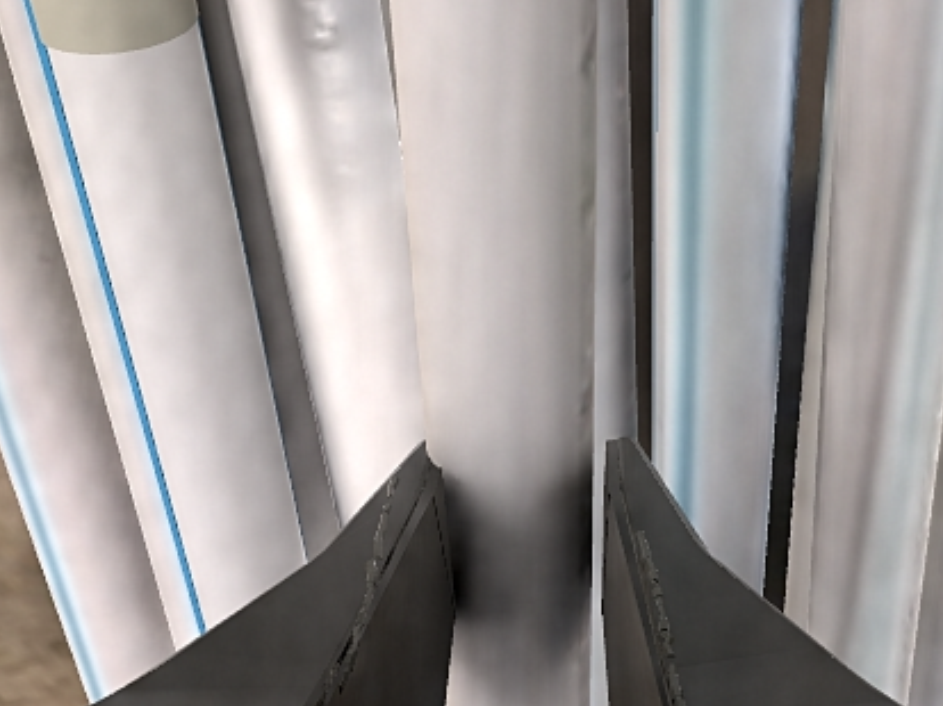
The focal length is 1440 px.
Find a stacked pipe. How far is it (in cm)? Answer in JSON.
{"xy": [752, 7], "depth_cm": 15.0}
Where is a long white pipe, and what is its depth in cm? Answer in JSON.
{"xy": [215, 468], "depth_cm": 18.5}
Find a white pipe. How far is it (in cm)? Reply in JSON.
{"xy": [520, 458], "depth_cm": 13.3}
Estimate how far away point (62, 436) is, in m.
0.200
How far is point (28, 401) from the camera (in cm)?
19.5
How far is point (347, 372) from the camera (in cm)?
18.3
